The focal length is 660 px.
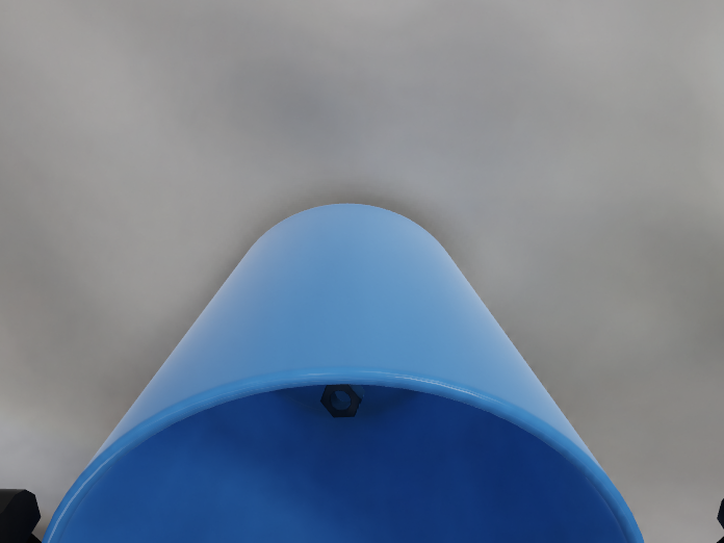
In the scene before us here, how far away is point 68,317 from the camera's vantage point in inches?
5.80

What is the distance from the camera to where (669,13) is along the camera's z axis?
0.411 feet

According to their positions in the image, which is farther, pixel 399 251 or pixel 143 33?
pixel 143 33

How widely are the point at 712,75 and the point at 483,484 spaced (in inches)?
3.52

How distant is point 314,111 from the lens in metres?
0.13

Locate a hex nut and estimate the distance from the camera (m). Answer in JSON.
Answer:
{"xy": [352, 390], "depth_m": 0.138}

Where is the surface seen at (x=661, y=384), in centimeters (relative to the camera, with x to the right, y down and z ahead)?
(6.9, 2.6, 15.5)

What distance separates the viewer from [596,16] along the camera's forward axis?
0.410 feet

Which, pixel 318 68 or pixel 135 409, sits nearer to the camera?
pixel 135 409

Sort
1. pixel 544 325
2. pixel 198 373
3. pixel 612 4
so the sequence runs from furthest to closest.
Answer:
pixel 544 325 → pixel 612 4 → pixel 198 373

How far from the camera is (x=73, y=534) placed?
6.9 cm

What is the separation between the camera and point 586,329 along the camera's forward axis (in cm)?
14.8

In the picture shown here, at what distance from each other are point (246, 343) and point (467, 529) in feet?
0.20

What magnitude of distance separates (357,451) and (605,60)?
92 mm

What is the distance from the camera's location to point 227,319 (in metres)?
0.08

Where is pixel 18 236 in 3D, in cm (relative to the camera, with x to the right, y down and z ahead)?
(-7.3, -0.7, 14.0)

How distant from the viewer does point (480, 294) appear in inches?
5.74

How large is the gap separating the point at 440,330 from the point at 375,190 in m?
0.07
